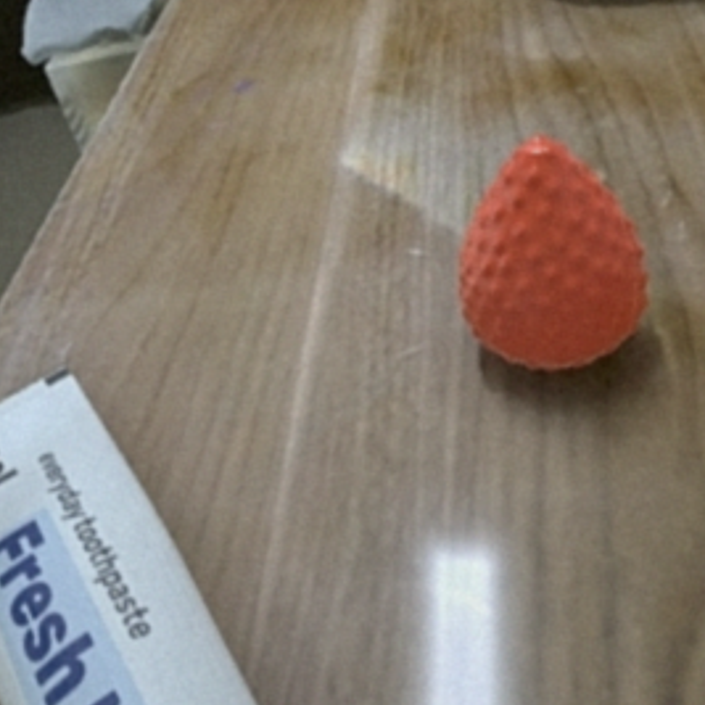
checking depth order, the orange-red dimpled toy at pixel (529, 236) or point (80, 658) nearer the camera?
=> point (80, 658)
checking depth order, point (159, 645) or point (260, 455) nearer the camera?
=> point (159, 645)
checking depth order, point (392, 109) or point (561, 349) nearer the camera?
=> point (561, 349)
